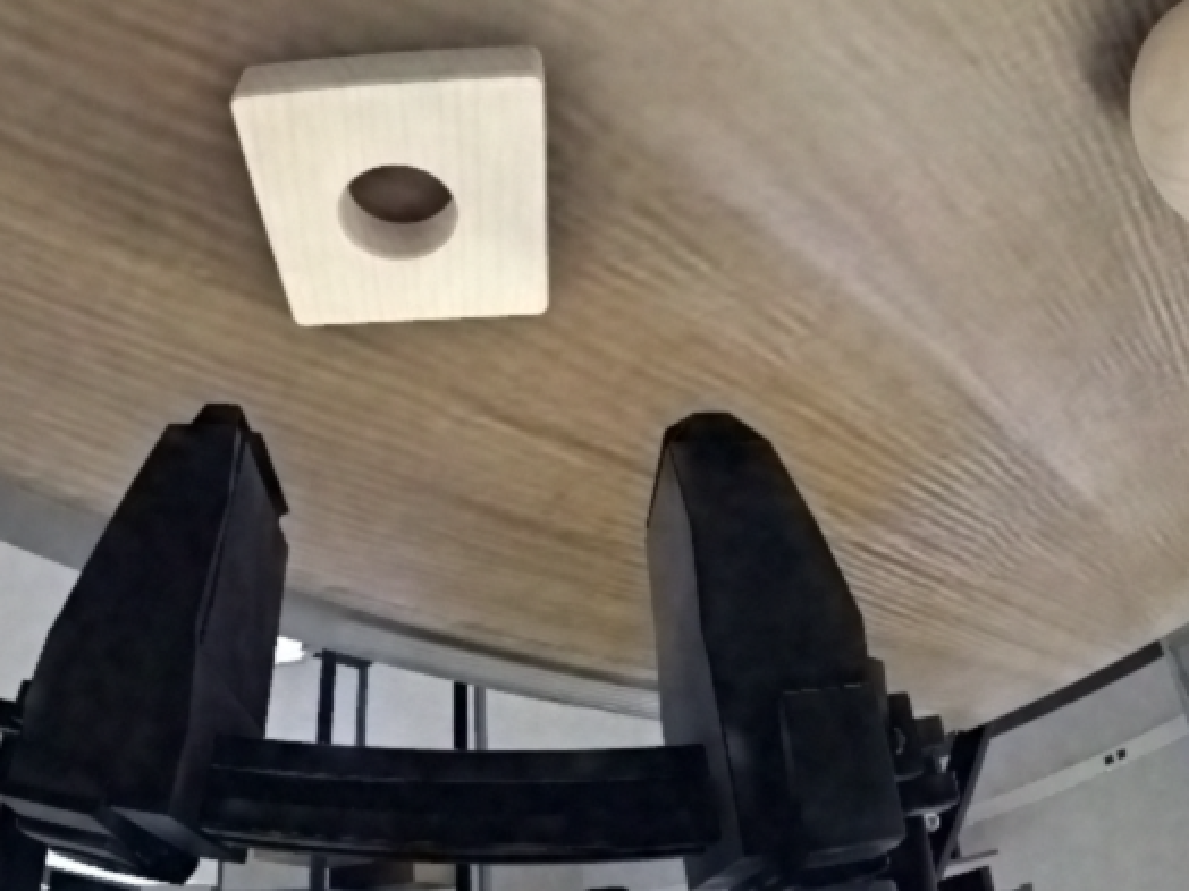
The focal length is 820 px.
is the square tile at [350, 116] thinner than 0.72 inches across
Answer yes or no. no
Please tell me the depth of the square tile at [350, 116] as seen from the camera. 4.1 inches
